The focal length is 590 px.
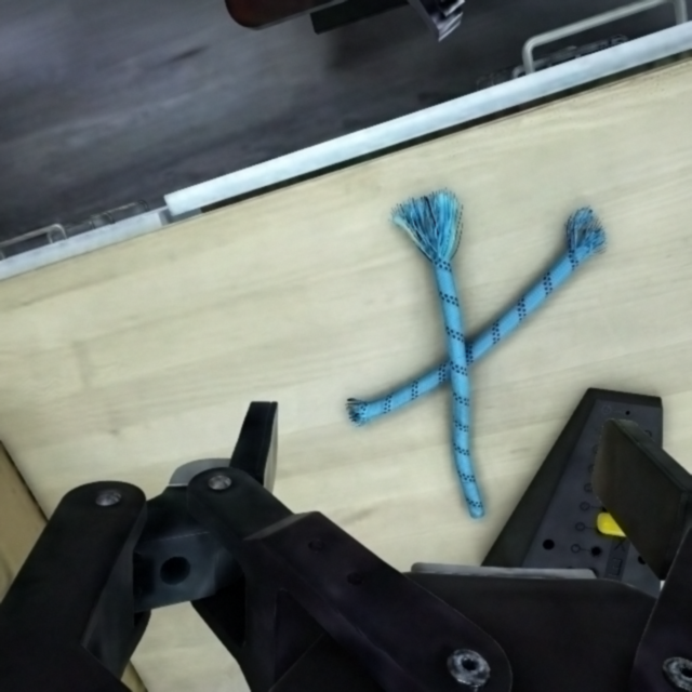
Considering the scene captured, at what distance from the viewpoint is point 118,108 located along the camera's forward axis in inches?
49.41

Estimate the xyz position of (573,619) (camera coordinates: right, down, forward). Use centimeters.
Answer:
(3.3, 4.0, 8.6)

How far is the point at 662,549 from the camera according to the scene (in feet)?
0.415

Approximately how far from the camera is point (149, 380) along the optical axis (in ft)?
1.659

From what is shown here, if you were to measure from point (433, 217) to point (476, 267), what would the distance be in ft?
0.178

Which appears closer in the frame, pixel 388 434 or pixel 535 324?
pixel 535 324

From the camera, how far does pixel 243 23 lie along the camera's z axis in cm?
51.9

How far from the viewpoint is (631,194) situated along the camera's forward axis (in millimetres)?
413

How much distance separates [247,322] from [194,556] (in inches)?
14.91

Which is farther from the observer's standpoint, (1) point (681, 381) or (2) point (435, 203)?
(1) point (681, 381)

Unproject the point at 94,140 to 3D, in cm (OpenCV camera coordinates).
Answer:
(-54.6, -44.7, 128.4)

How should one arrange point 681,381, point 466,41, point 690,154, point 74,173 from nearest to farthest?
point 690,154, point 681,381, point 466,41, point 74,173

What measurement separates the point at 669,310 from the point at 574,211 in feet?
0.348

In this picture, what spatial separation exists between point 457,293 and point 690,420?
0.698ft

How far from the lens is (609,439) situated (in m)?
0.153

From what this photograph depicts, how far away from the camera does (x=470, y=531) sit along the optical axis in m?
0.528

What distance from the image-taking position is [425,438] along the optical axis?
0.499m
